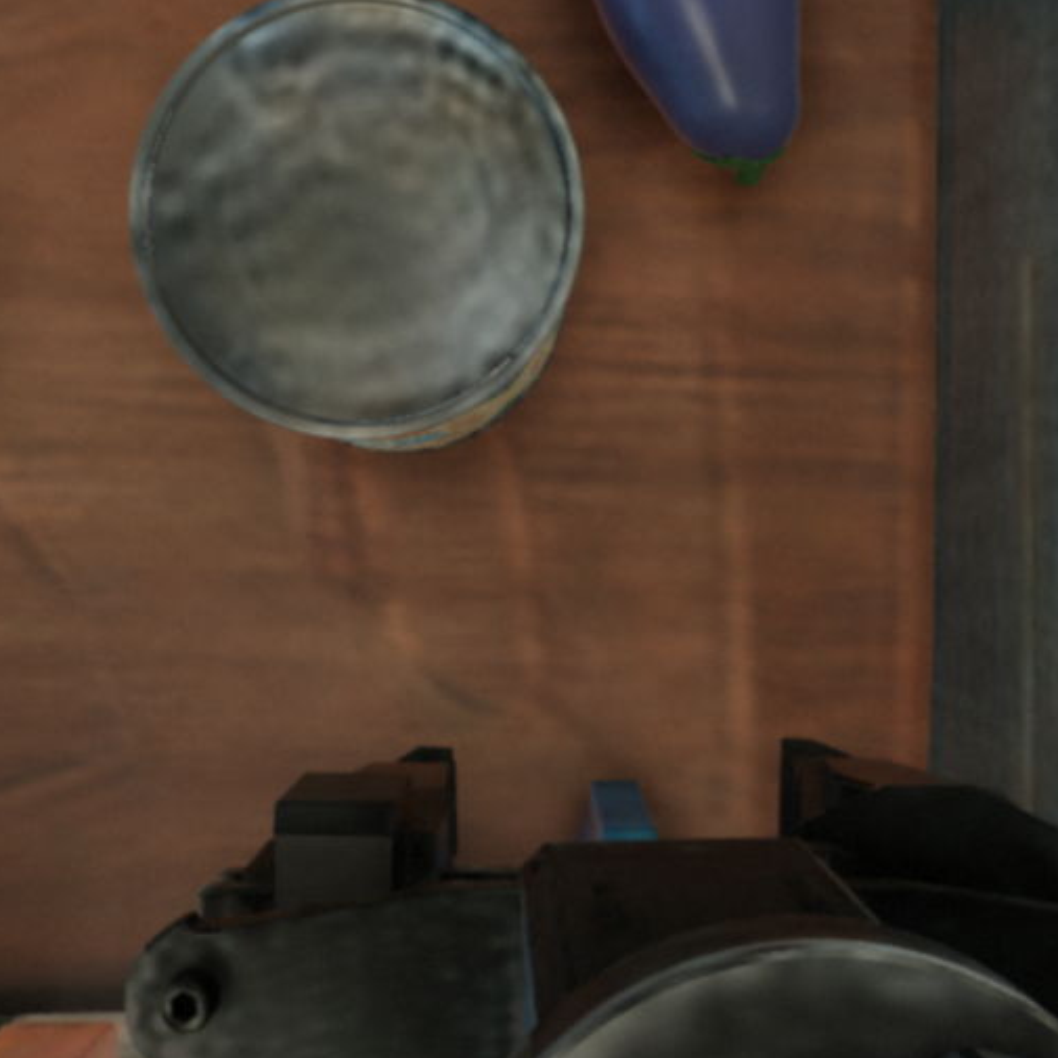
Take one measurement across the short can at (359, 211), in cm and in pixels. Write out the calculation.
Physical span ≈ 6.6 cm
Endpoints: (136, 151), (576, 270)
Apparent span = √((576 - 136)² + (270 - 151)²) = 456 px
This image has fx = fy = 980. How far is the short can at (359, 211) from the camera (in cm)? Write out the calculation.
Depth = focal length × physical span / apparent span = 980 × 6.6 / 456 = 14.2 cm
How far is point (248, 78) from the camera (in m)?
0.142
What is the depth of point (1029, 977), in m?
0.088
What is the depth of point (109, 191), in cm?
19.4
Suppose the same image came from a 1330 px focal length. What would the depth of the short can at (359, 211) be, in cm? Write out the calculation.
Depth = focal length × physical span / apparent span = 1330 × 6.6 / 456 = 19.2 cm
